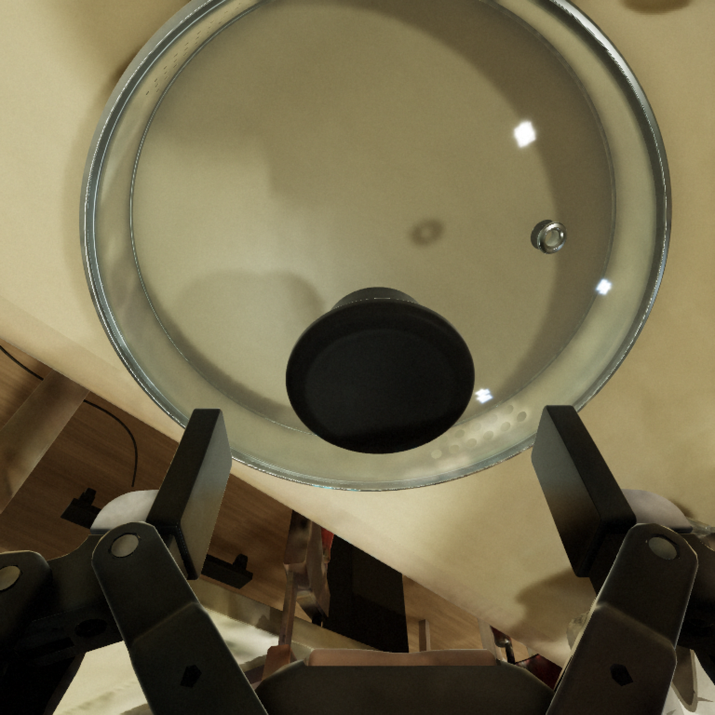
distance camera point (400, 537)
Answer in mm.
It's 311 mm away.
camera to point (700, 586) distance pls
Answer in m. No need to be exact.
Roughly 0.09 m from the viewpoint.
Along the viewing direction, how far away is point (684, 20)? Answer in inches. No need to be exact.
Somewhere near 6 in.
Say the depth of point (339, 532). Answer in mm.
Maybe 308 mm.
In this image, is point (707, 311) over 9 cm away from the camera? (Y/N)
Y
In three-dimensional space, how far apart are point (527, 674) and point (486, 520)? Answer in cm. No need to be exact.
I get 24 cm.
